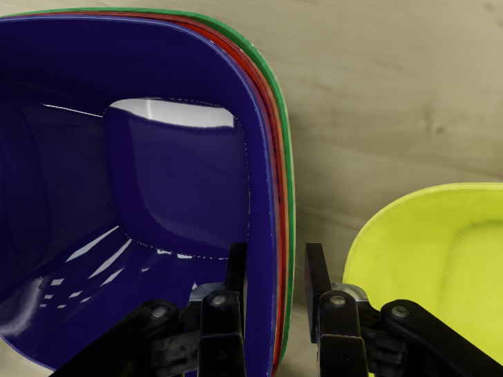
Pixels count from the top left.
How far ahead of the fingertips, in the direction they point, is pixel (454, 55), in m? 0.066 m.
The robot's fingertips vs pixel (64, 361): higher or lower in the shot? Higher.
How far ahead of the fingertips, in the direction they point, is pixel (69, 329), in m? 0.065 m.
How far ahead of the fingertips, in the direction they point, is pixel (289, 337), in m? 0.095 m.
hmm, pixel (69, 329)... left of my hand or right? Left.
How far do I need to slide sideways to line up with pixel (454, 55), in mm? Right 90 mm.
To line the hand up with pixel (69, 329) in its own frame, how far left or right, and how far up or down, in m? Left 0.128 m, down 0.088 m.
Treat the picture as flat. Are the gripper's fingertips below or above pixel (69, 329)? Above.
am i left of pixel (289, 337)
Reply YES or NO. YES.
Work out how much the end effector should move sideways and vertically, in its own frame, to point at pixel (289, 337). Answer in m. Right 0.013 m, down 0.118 m.
